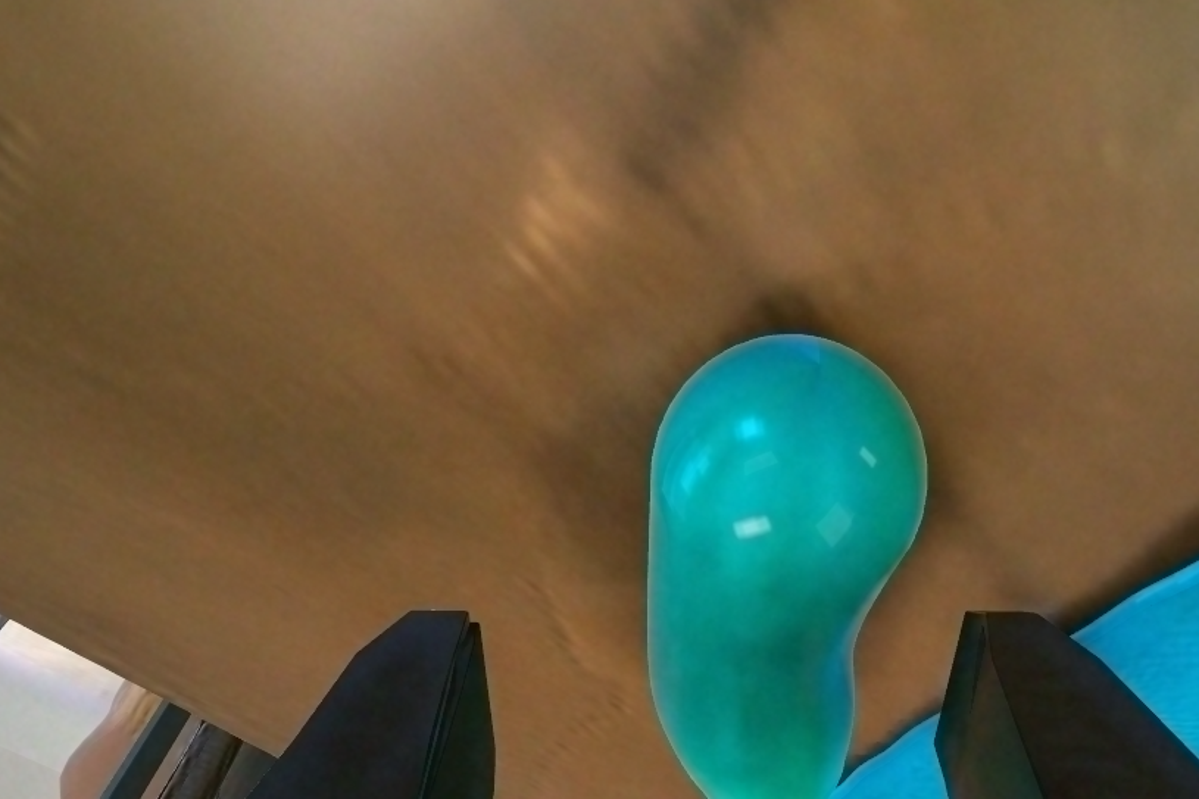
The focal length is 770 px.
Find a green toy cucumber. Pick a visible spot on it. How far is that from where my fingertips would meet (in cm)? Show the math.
Where the fingertips would meet: pixel (719, 686), depth ~ 8.8 cm
Green toy cucumber: pixel (755, 623), depth ~ 6.6 cm
Ahead = object depth - fingertip depth = 6.6 - 8.8 = -2.2 cm
Right of the fingertips ~ 0.2 cm
Down from the fingertips ~ -1.4 cm
Straight-line distance = sqrt(ahead**2 + right**2 + down**2) = sqrt((-2.2)**2 + 0.2**2 + (-1.4)**2) = 2.6 cm
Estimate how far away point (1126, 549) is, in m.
0.091
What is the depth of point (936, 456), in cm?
8.5
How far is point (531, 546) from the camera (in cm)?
10.5
